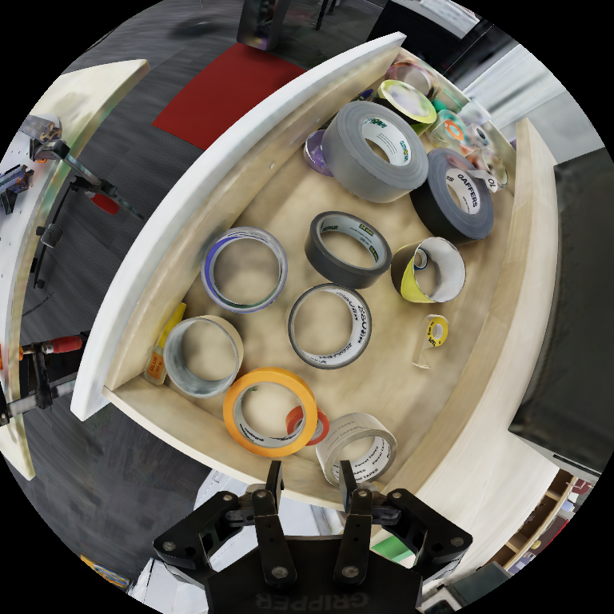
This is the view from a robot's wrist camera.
What's the as-the-crow-flies distance from the orange tape seen at 241,425 to the black tape roll seen at 362,336? (Unit: millimeters) Answer in JSON.
Answer:
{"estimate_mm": 170}
What's the as-the-crow-flies distance from the large grey tape roll seen at 366,178 to the dark tape roll seen at 456,219? (Unit: millimeters) Answer in JSON.
Answer:
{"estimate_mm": 145}
What's the as-the-crow-flies distance from point 378,83 to point 124,202? (Unit: millimeters) Answer in JSON.
Answer:
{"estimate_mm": 506}
What's the as-the-crow-flies distance from point 456,93 to point 270,400? (Unit: millimeters) Answer in JSON.
Answer:
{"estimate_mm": 624}
What's the as-the-crow-flies distance from point 224,228 to point 472,232? (Unit: millimeters) Answer in JSON.
Answer:
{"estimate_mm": 332}
i need the depth for the orange tape seen at 241,425
(Unit: millimeters) Answer in JSON.
Answer:
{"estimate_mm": 236}
Camera-to-large grey tape roll seen at 366,178 range? (Unit: millimeters) Answer in JSON.
Answer:
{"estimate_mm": 227}
